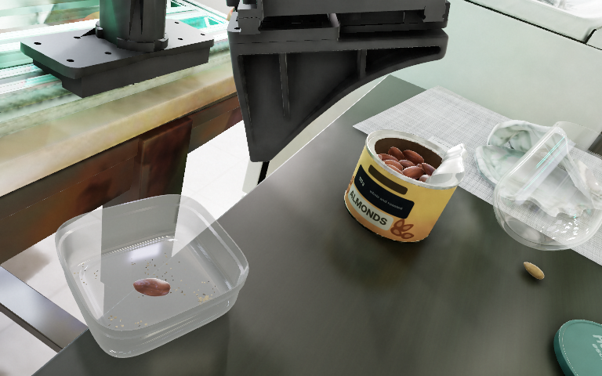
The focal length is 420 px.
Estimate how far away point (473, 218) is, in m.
0.42
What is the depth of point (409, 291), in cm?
31.1
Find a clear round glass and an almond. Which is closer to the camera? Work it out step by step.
Clear round glass: pixel (559, 176), depth ≈ 34.8 cm
Almond: pixel (148, 286), depth ≈ 24.2 cm
Comparison: 24.2 < 34.8
Closer: almond
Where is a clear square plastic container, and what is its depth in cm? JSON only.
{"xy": [167, 228], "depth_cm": 29.0}
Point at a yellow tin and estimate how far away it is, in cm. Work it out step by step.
Location: (413, 203)
Edges: (356, 165), (448, 200)
Apparent size = √((448 − 356)² + (200 − 165)²) = 98 px
Actual size ≈ 8.0 cm
Depth = focal length × actual size ÷ apparent size = 420 × 8.0 ÷ 98 = 34.3 cm
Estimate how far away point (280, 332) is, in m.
0.25
